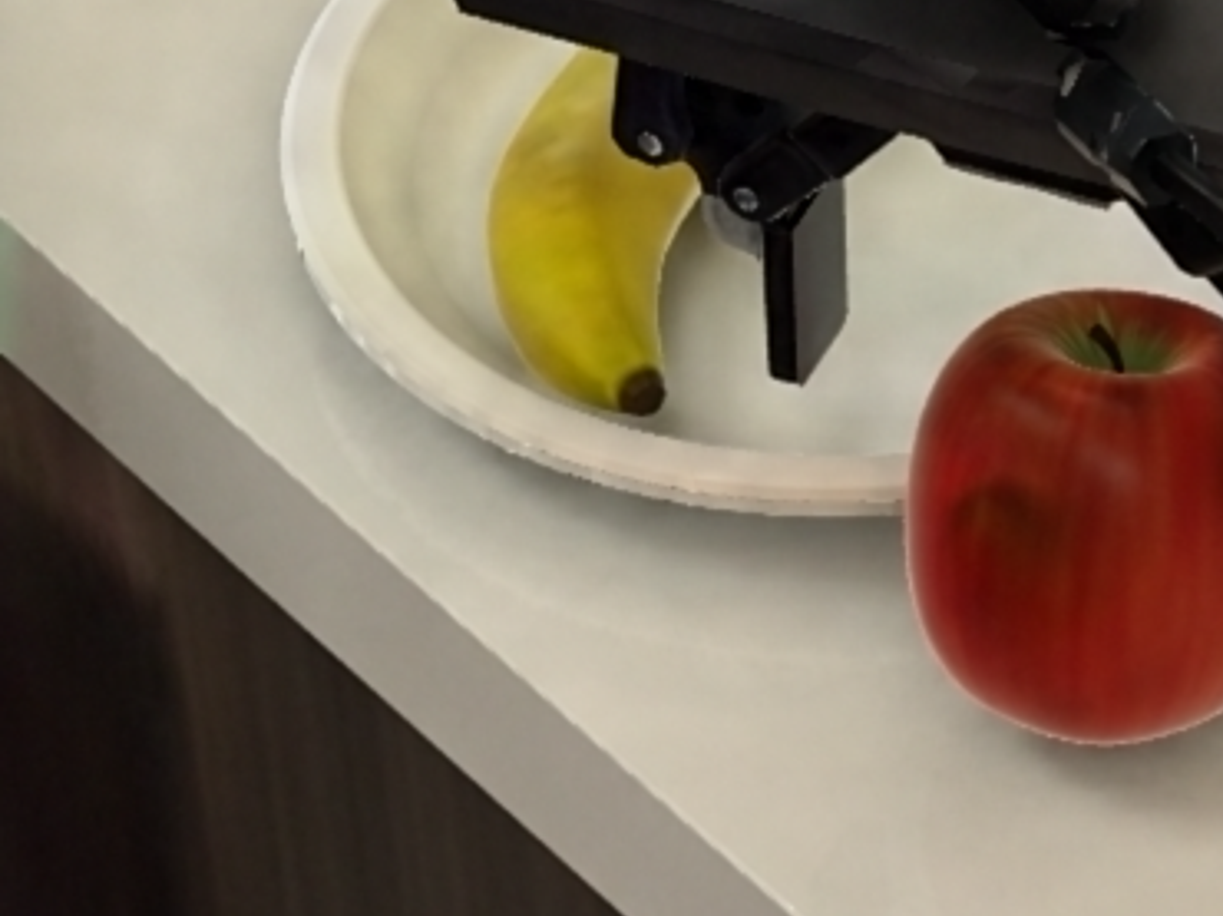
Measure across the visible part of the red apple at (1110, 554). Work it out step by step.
True span: about 8.1 cm
Edge pixels: (1110, 288), (1110, 744)
Span in pixels = 744 - 288 = 456 px
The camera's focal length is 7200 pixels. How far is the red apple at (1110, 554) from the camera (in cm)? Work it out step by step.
Depth = focal length * true span / span in pixels = 7200 * 8.1 / 456 = 127.9 cm
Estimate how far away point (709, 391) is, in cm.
134.9
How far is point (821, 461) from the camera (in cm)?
130.7
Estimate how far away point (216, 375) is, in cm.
136.5
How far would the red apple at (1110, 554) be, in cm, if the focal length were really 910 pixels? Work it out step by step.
Depth = focal length * true span / span in pixels = 910 * 8.1 / 456 = 16.2 cm
